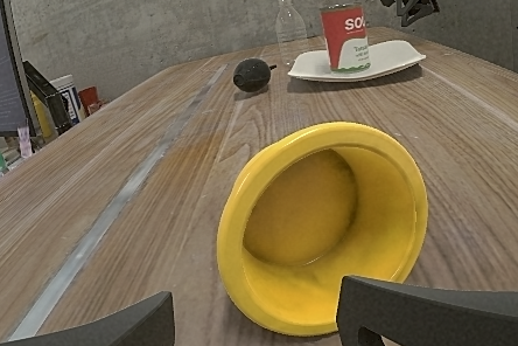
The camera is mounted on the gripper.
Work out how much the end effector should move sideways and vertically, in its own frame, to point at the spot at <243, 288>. It's 0.1 inches to the left and 0.5 inches down in the gripper's frame.
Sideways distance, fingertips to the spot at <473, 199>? 5.6 inches to the right, roughly.
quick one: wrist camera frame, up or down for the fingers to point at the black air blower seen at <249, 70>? Up in the wrist-cam view.
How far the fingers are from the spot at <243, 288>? 1.4 inches, roughly.
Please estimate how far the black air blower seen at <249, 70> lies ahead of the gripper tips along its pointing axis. Still 16.3 inches.
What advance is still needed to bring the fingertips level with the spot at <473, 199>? Looks like 3.4 inches.
